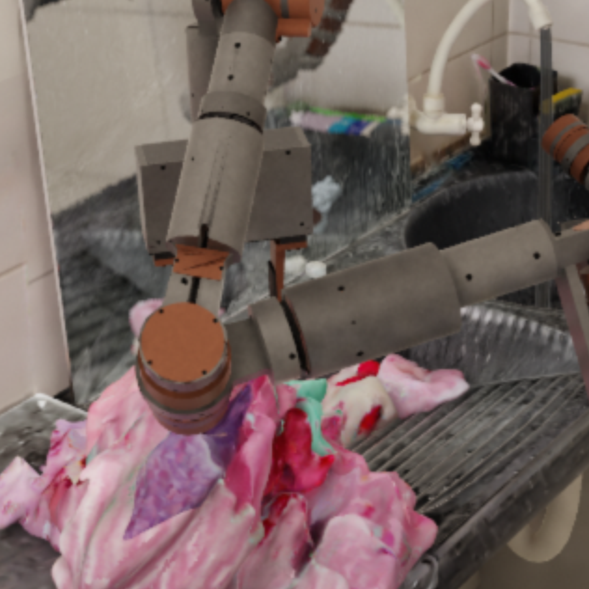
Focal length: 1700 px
**For the light pink garment at (409, 394) and the spot at pixel (519, 179), which is farther from the camera?
[A] the spot at pixel (519, 179) [B] the light pink garment at (409, 394)**
[A]

**distance from camera to the spot at pixel (220, 243)?
[A] 0.74 metres [B] 0.25 metres [C] 1.25 metres [D] 0.43 metres**
[C]

**Find the depth of the spot at pixel (101, 45).
[A] 1.09 metres [B] 0.66 metres [C] 1.78 metres**
[C]

**Judging from the image, how far is the spot at pixel (202, 334) from the light pink garment at (409, 394)?
[A] 6.59 metres [B] 0.80 metres [C] 1.62 metres [D] 3.27 metres**
[B]

**Check whether the spot at pixel (166, 222) lies at a greater depth than the spot at pixel (556, 32).
[A] No [B] Yes**
[A]

